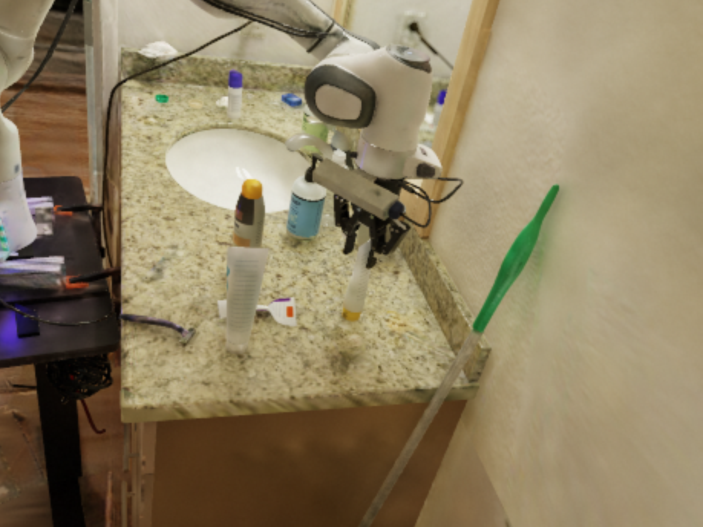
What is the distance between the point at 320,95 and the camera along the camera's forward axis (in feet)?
3.272

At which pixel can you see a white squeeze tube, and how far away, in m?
(349, 302), 1.213 m

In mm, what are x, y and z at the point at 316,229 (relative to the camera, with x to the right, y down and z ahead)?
(-70, -69, 1405)

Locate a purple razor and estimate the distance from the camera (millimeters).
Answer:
[187,334], 1119 millimeters

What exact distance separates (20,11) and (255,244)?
1.650ft

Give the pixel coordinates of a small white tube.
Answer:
(287, 311)

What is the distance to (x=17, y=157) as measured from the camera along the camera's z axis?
1.252 m

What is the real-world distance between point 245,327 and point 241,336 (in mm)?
18

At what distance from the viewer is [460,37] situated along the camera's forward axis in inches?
48.78

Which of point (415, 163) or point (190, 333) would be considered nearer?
point (415, 163)

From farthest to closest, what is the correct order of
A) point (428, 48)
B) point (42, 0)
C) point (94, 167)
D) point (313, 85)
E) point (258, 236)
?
point (94, 167)
point (428, 48)
point (258, 236)
point (42, 0)
point (313, 85)

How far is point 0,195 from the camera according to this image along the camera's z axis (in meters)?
1.250

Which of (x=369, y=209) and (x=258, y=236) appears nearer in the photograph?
(x=369, y=209)

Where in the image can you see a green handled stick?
(501, 282)

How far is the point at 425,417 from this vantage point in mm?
1151

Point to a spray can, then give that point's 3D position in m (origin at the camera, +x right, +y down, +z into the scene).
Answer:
(248, 232), at (-0.178, -0.054, 1.218)

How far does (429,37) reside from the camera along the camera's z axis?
1.363m

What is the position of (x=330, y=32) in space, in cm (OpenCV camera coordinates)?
(-3.3, -35.3, 107.8)

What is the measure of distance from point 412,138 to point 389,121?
51 millimetres

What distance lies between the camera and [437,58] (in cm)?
132.9

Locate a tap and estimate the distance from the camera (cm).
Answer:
(325, 147), 165.4 cm

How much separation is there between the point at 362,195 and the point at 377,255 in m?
0.167

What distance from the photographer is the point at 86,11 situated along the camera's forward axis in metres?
1.963
